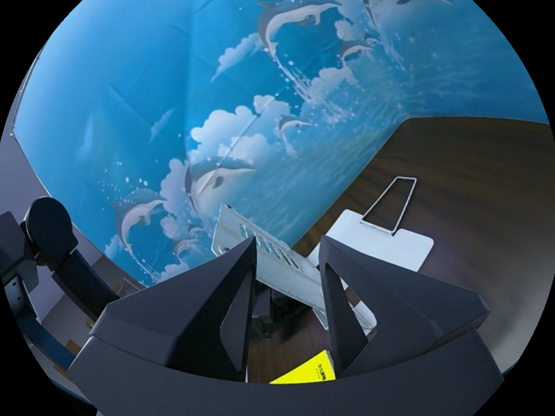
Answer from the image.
Point (79,294) is at a depth of 22.3cm.
The camera's distance to point (214,357) comes out to 3.2cm.
Relative to point (394,382), point (484,167) is further back by 13.4cm.
